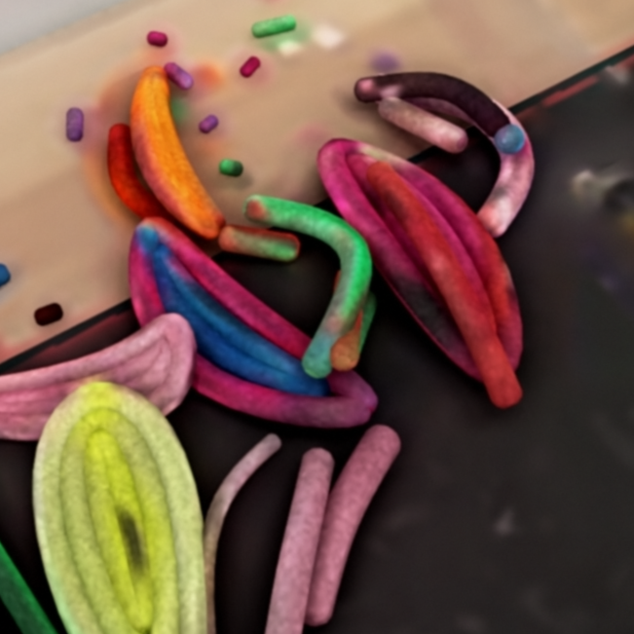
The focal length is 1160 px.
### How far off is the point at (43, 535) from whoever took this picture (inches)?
Approximately 8.3 in.

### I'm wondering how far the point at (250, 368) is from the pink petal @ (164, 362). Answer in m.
My estimate is 0.017 m.

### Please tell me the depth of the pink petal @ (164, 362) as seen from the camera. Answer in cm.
About 22.4 cm from the camera.

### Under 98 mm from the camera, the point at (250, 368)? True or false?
False.

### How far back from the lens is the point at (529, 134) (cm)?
Roughly 25.7 cm from the viewpoint.

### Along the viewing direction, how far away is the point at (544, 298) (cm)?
Maybe 23.6 cm.

